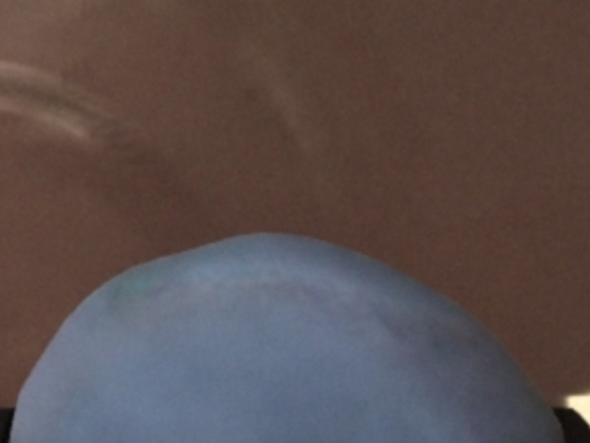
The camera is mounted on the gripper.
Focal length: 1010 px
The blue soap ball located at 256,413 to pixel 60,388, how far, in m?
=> It's about 0.019 m.
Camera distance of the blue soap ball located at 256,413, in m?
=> It's about 0.088 m away.
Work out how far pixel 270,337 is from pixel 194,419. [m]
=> Around 0.010 m, point to point.
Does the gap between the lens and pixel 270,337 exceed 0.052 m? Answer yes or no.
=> yes
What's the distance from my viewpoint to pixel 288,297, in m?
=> It's roughly 0.089 m from the lens.
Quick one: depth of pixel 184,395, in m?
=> I'd estimate 0.088 m.
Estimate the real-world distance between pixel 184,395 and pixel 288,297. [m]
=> They're about 0.012 m apart.
